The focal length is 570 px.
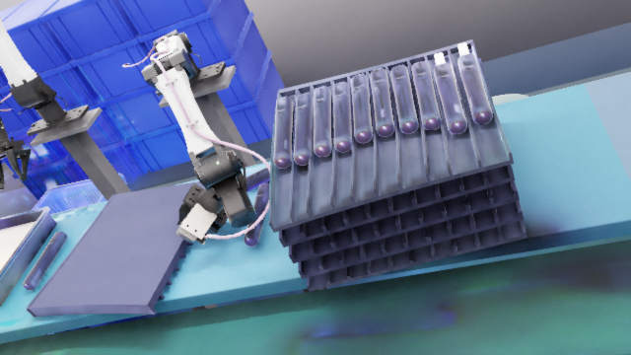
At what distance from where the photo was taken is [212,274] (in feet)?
3.94

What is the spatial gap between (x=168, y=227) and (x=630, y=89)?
104.0cm

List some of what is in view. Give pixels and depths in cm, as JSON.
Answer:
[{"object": "dark purple slab", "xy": [114, 270], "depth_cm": 128.8}, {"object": "purple-grey tube", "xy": [320, 121], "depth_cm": 103.6}, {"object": "dark blue tray", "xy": [37, 232], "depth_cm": 155.9}]

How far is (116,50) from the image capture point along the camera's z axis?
9.692ft

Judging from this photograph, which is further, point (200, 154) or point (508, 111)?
point (508, 111)

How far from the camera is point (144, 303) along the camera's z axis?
116.0 cm

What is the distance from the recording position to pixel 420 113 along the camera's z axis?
3.218 feet

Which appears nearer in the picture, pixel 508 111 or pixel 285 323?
pixel 285 323

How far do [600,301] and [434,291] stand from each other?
271 millimetres

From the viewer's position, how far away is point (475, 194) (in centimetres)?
95.1

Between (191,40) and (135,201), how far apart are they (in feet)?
5.26

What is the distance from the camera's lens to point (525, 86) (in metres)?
2.71

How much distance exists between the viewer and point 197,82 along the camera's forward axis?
4.968ft

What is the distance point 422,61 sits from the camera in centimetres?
107.0

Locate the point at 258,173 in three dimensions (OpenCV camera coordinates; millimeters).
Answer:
(-136, -11, 1379)

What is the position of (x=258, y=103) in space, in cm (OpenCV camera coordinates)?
(-31.3, -41.1, 316.3)

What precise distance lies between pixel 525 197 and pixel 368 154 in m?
0.31

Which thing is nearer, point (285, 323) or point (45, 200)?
point (285, 323)
